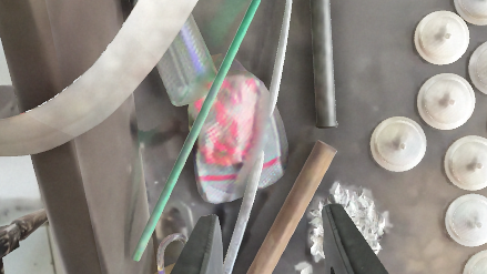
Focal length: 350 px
Prompt: What lateral correction lines the TCP up with the white lid at column 460, row 222?
Response: 9.9cm right.

Prompt: Would moving the gripper 7cm in its pointing direction leave it still before pixel column 146, row 237? True or false?
Response: False.

Prompt: what depth is the grey steel rod at column 325, row 102 at
Response: About 17.0cm.

Prompt: how far left-right is pixel column 223, row 144 relative to the hand
Response: 1.8cm left.

Prompt: Is the thin green rod at column 249, row 17 on the gripper's line, within 0.9cm? True or false?
Response: False.

Prompt: Compute the distance between the fingertips and pixel column 200, row 67.
Response: About 9.0cm.

Prompt: How much does the wrist need to advance for the fingertips to be even with the white lid at column 460, row 222?
Response: About 4.2cm.

